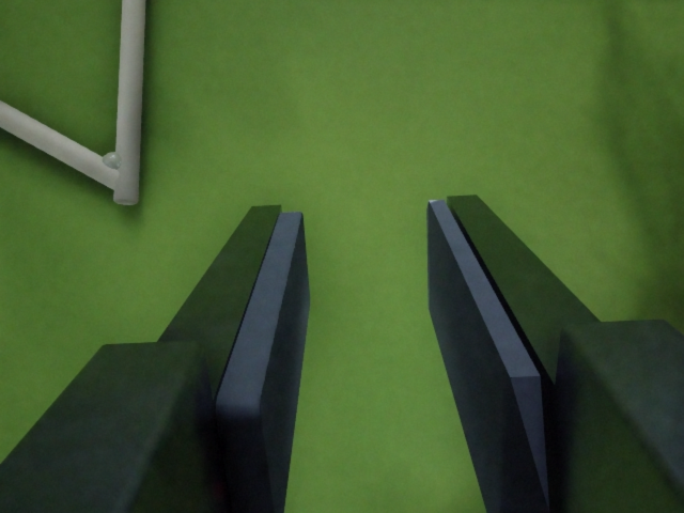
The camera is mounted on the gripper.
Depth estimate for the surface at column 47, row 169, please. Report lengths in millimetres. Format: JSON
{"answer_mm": 117}
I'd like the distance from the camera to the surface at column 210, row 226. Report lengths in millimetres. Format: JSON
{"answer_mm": 117}
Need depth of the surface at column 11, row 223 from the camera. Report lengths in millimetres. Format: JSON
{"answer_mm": 114}
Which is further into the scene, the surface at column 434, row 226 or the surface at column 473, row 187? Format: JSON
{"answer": "surface at column 473, row 187"}
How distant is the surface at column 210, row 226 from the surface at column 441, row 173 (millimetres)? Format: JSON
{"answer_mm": 50}
